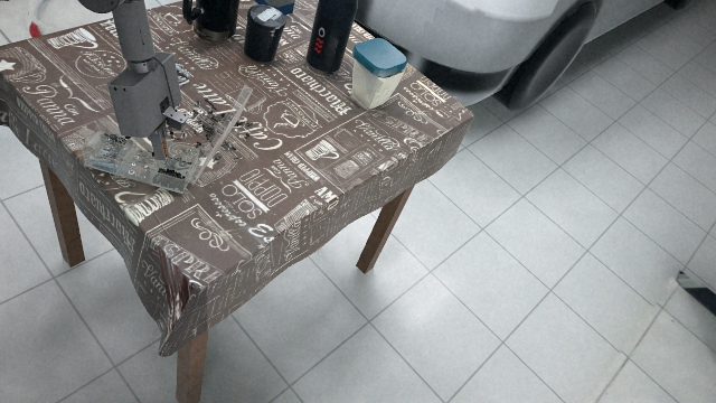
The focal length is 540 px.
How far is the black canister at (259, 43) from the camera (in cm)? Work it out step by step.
Actual size ~ 7.5 cm
Endpoints: (245, 39), (277, 48)
Apparent size = sqrt((277 - 245)**2 + (48 - 39)**2) = 33 px
Distance from the camera = focal length * actual size / apparent size = 540 * 7.5 / 33 = 122.7 cm
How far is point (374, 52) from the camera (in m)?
1.188
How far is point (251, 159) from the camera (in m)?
1.067
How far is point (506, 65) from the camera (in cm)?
220.3
